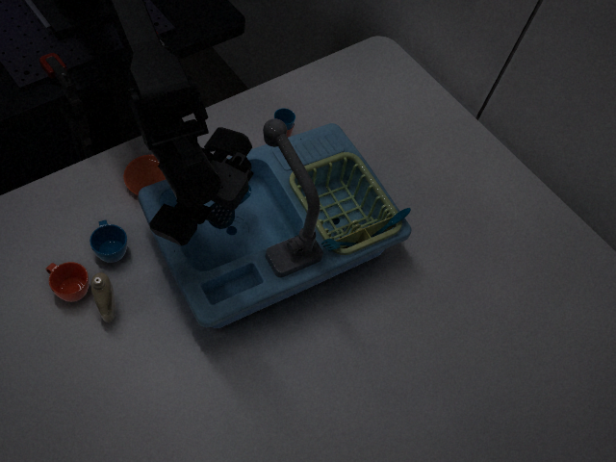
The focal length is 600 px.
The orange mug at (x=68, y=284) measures 5.9cm across.
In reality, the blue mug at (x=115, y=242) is 6.1cm wide.
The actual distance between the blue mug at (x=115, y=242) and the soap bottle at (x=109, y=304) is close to 14.3cm.
